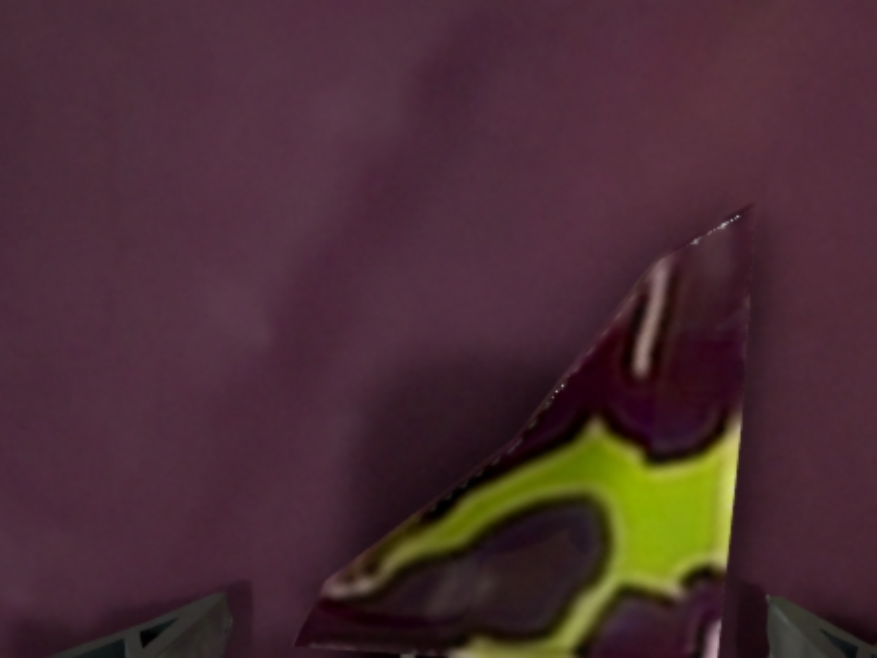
How far do I need to slide sideways to line up with point (308, 68)? A rough figure will do.
=> Left by 0.02 metres.
The gripper must shift which way to line up with point (387, 37), left or right?
=> Left.
how far forward must the claw go to be level with point (387, 37)
A rough figure will do.
=> 0.01 metres.
